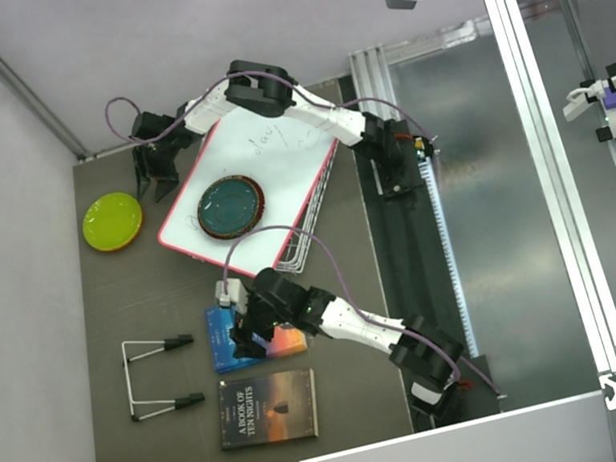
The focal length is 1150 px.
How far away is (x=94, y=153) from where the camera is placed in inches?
115.25

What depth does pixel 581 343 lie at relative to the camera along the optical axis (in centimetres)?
232.3

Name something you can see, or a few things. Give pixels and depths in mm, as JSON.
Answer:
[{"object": "white wire dish rack", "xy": [305, 222], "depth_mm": 2496}, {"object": "teal plate", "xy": [219, 212], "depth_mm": 2543}, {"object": "green plate", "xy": [123, 211], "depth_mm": 2773}]

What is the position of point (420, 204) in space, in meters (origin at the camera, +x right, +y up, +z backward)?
(0.251, 0.060, -2.556)

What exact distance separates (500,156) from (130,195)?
90.1 cm

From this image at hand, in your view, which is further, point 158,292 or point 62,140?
point 62,140

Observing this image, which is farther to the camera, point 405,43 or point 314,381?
point 405,43

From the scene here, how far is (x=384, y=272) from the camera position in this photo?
2.546 metres

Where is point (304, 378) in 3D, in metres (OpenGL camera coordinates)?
(-0.008, -0.314, -2.439)

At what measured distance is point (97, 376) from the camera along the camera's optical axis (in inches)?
102.83

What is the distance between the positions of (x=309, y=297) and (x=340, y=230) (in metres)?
0.475

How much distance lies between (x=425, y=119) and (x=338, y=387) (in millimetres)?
661

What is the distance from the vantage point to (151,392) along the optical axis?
255.6 centimetres

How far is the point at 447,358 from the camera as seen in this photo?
194.0 centimetres

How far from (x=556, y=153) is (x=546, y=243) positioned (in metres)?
1.059

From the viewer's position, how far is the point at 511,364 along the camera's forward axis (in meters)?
2.347

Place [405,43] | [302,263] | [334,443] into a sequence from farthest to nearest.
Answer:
[405,43]
[302,263]
[334,443]

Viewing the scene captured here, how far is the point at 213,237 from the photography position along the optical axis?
8.242ft
